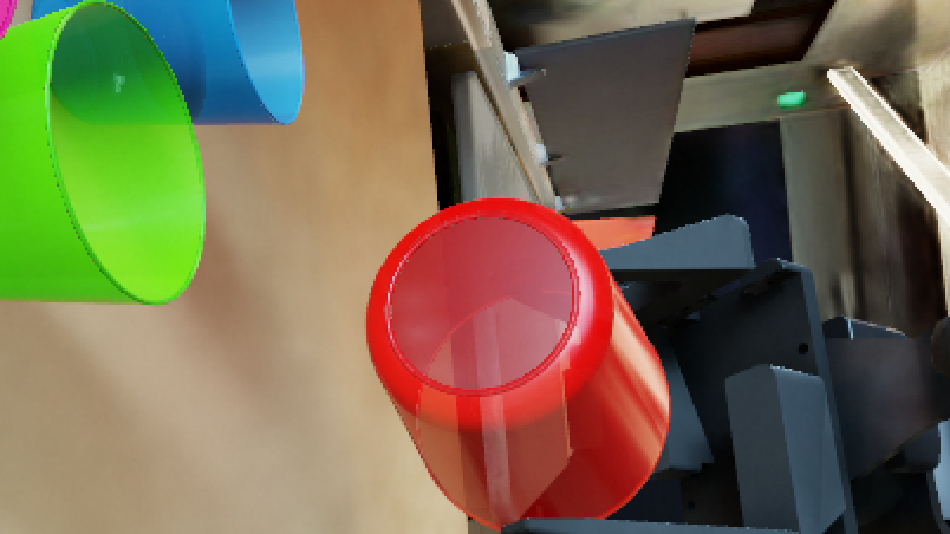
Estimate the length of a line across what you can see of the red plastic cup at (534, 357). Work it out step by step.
Physical size: about 5.9 cm
Opposite edges: (405, 427), (630, 307)
Size in pixels = sqrt((630 - 405)^2 + (427 - 307)^2) = 255 px
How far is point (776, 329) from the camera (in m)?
0.303
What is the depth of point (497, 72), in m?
1.566
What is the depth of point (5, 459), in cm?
30.5
